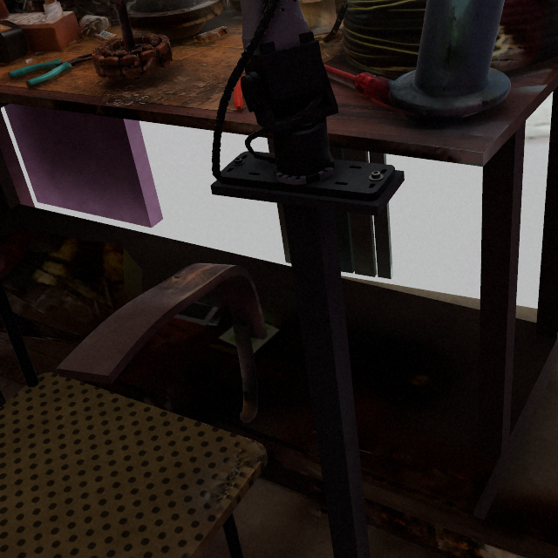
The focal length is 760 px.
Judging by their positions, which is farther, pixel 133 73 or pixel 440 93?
pixel 133 73

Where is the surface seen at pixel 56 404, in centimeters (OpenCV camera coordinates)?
(-37.5, 21.2, 128.4)

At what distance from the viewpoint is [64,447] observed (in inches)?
47.12

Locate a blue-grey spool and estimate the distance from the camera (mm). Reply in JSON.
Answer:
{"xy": [454, 40], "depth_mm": 907}

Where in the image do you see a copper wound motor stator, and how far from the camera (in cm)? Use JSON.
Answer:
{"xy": [125, 60], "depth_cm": 118.6}

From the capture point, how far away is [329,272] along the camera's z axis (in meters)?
0.933

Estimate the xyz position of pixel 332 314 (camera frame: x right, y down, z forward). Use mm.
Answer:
(68, 45, 965)

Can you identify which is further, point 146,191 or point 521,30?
point 146,191

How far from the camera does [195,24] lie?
1.410 m

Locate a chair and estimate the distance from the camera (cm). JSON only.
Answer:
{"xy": [86, 450], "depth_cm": 118.5}

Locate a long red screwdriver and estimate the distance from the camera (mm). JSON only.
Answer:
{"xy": [365, 86], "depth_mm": 1048}

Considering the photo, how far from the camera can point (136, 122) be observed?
2.301m

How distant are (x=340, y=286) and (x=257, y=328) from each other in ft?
0.446

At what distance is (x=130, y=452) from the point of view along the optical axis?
1.170 meters

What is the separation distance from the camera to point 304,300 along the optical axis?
96.2cm

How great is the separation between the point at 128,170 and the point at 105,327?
160.4 cm

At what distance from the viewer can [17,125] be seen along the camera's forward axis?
2.547 m

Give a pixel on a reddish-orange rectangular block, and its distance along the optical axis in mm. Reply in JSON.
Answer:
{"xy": [42, 32], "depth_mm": 1459}

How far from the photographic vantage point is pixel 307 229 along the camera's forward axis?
89.5 centimetres

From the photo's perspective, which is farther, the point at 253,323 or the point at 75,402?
the point at 75,402

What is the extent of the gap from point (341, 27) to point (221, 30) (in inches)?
8.99

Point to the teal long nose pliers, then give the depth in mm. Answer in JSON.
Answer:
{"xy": [65, 65], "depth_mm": 1341}

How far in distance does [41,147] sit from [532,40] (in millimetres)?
1883
